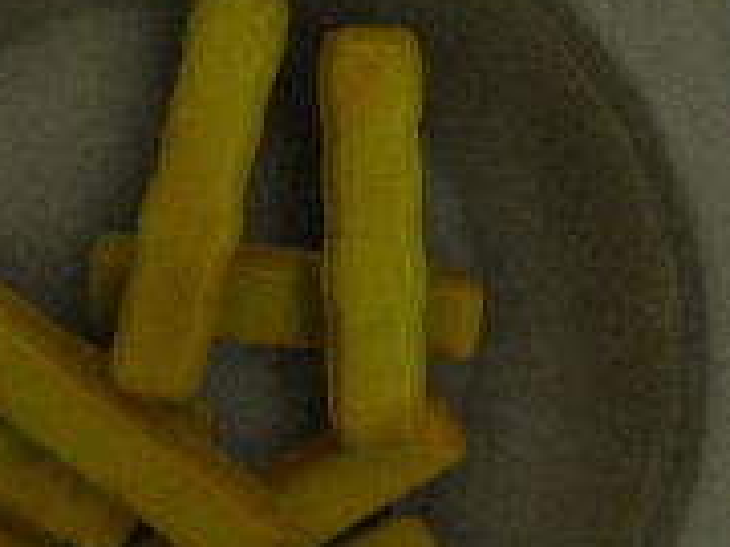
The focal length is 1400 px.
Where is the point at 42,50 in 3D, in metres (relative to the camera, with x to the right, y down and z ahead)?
(-0.043, -0.029, 0.187)

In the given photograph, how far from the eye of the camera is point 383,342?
176 mm

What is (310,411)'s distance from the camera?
0.20 meters

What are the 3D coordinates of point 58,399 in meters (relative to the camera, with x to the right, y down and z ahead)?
(-0.038, 0.016, 0.173)

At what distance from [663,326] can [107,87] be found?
8.0 centimetres

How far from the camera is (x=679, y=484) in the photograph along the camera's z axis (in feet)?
0.58

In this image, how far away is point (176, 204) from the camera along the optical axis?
17.2 cm

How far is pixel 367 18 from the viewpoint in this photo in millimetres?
186

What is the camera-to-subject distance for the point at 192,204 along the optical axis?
172 millimetres

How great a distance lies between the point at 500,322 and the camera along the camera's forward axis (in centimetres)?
20.2

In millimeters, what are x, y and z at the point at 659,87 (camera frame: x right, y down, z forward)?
(33, -21, 160)

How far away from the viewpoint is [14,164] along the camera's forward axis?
190 mm

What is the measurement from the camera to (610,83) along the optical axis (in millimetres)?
163
